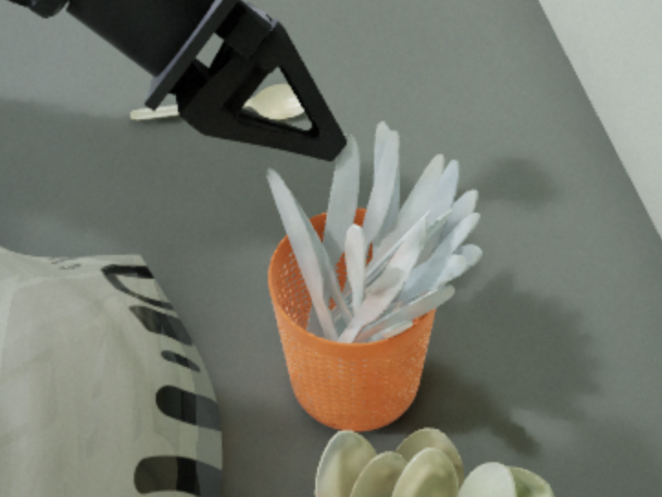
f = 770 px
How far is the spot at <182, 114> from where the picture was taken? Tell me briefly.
It's roughly 38.2 centimetres from the lens.
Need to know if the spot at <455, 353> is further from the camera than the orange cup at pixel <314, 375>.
Yes.
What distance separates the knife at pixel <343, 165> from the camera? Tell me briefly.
About 42.8 centimetres from the camera.
